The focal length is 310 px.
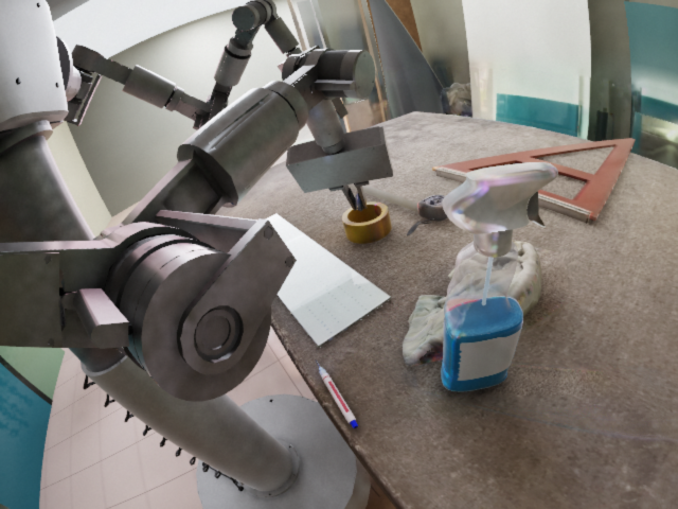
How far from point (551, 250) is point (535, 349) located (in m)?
0.228

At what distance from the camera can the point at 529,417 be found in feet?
0.889

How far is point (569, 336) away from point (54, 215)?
678mm

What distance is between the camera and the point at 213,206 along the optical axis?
23.4 centimetres

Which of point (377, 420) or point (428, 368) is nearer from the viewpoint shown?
point (377, 420)

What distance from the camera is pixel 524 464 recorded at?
0.752 ft

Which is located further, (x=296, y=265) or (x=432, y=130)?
(x=432, y=130)

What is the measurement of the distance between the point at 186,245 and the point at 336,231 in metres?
0.598

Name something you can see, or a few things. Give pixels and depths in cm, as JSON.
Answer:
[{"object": "white marker", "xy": [350, 419], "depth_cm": 33.1}, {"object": "blue spray bottle", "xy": [479, 361], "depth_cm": 28.1}, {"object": "yellow roll", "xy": [360, 229], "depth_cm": 62.3}, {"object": "red brown set square", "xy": [595, 183], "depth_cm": 57.5}]

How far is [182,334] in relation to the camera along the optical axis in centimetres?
9.9

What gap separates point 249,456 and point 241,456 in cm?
2.6

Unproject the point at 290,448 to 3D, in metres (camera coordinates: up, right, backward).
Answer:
(-0.546, -0.136, -0.740)

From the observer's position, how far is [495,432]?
0.273m

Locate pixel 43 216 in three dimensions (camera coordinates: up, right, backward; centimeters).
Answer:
(4.3, -33.8, -23.3)

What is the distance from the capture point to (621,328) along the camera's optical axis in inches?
11.85

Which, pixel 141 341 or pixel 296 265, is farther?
pixel 296 265

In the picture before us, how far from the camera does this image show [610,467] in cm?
17.8

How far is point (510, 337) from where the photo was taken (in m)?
0.260
